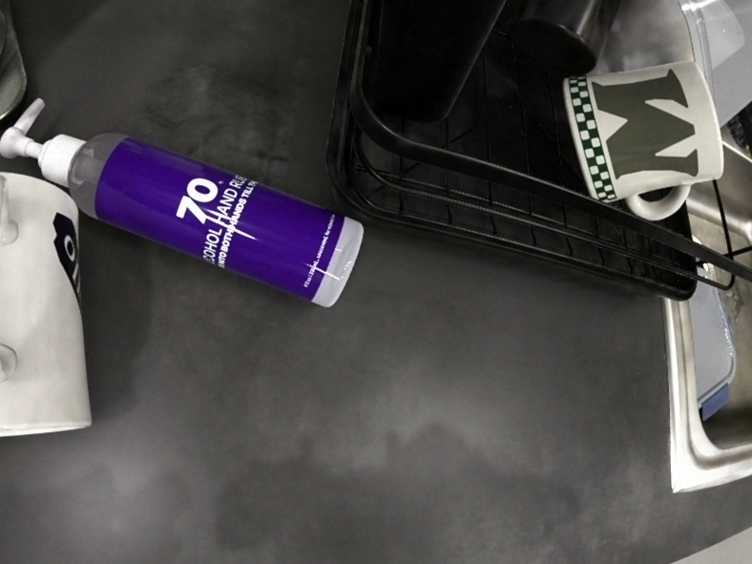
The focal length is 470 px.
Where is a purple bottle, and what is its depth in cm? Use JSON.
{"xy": [320, 269], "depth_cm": 21.9}
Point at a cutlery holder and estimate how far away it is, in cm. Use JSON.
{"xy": [421, 25], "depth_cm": 17.4}
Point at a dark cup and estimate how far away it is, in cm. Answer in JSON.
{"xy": [564, 29], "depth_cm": 23.2}
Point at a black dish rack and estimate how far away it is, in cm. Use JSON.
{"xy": [361, 110], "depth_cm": 15.0}
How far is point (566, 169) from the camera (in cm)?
31.5
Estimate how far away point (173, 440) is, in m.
0.23
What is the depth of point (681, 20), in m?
0.20
